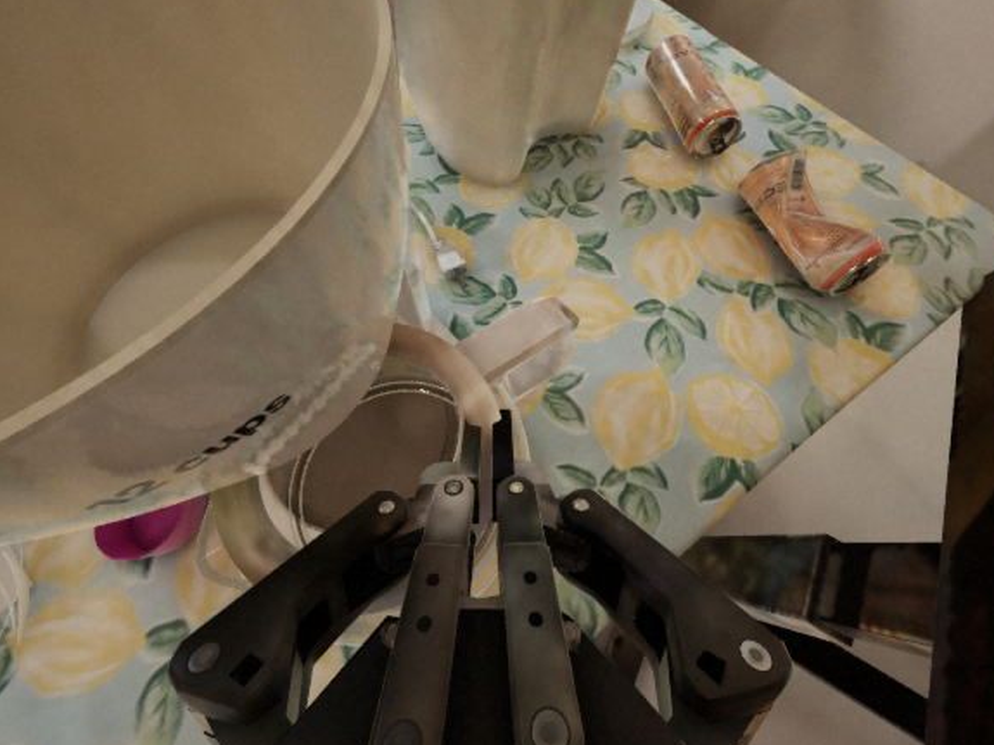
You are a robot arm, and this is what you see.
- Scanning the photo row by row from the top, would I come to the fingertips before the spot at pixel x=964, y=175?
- No.
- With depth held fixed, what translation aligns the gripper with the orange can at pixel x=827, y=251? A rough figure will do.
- 12 inches to the right; 0 inches up.
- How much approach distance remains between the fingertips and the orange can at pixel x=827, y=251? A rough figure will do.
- 9 inches.
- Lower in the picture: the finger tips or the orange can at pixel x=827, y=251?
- The finger tips.
